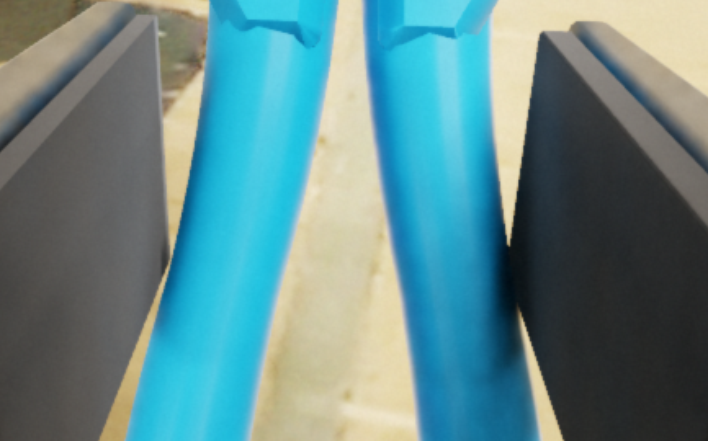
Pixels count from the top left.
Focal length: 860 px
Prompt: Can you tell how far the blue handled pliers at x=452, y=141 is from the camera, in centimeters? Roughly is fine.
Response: 9 cm

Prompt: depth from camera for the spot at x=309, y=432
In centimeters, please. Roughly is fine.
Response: 16 cm

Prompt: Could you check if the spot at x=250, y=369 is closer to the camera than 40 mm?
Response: nope

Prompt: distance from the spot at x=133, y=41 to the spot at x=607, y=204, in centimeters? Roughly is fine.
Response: 4 cm

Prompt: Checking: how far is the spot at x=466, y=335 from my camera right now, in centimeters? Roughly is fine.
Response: 9 cm

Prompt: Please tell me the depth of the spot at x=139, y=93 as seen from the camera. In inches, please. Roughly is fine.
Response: 3 in

